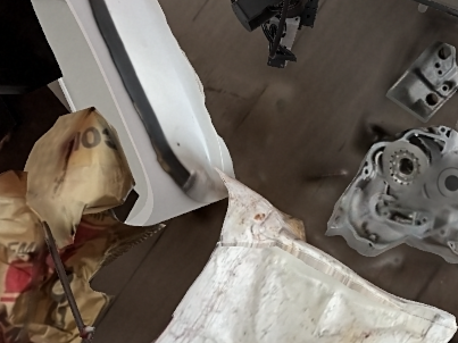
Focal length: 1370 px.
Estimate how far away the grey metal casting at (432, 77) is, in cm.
245.2
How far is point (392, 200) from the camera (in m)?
2.38
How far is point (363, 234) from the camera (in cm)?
235.1
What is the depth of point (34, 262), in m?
2.12
